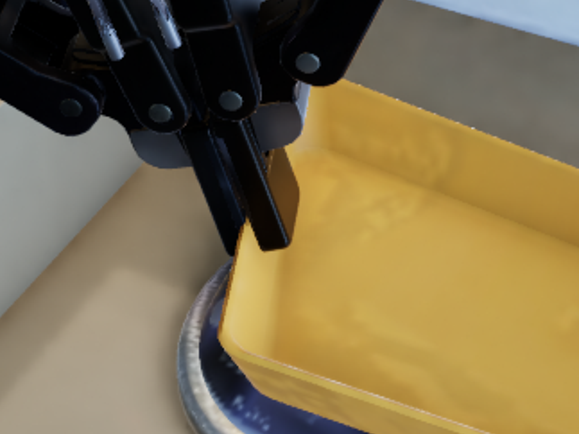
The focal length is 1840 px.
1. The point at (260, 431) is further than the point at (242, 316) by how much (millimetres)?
325 millimetres.
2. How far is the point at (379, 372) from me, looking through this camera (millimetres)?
394 millimetres.
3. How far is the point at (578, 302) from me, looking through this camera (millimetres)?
413 millimetres.
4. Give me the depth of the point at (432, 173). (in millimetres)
440 millimetres.
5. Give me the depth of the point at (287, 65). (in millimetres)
375 millimetres.
